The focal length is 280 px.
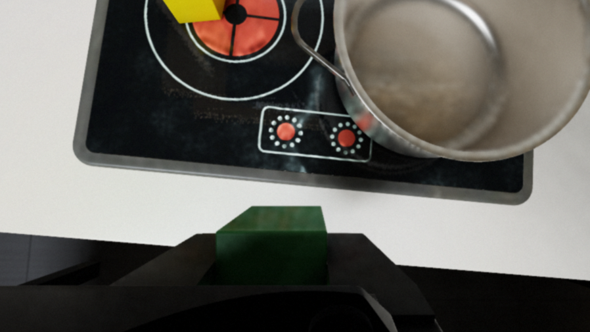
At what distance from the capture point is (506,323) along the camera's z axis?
0.70 m

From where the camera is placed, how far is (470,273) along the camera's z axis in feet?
2.32

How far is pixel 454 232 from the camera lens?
166 mm

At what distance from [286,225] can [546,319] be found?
1.00 m

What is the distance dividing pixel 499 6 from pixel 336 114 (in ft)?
0.38

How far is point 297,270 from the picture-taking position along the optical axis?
63mm

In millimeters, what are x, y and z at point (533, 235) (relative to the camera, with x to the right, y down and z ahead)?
(151, 44, 166)

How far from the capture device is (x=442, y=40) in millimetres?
171

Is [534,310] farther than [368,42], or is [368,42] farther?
[534,310]

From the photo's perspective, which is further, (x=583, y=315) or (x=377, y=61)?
(x=583, y=315)

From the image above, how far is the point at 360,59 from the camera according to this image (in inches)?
6.70

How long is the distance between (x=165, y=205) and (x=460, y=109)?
0.19 metres

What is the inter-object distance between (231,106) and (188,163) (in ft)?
0.14

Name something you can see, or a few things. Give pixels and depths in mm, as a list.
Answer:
- silver pot (533, 55): 147 mm

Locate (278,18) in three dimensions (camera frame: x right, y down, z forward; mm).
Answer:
(-10, -91, 173)

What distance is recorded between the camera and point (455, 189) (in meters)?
0.16

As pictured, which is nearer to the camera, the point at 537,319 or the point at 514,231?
the point at 514,231

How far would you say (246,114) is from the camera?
0.17 metres
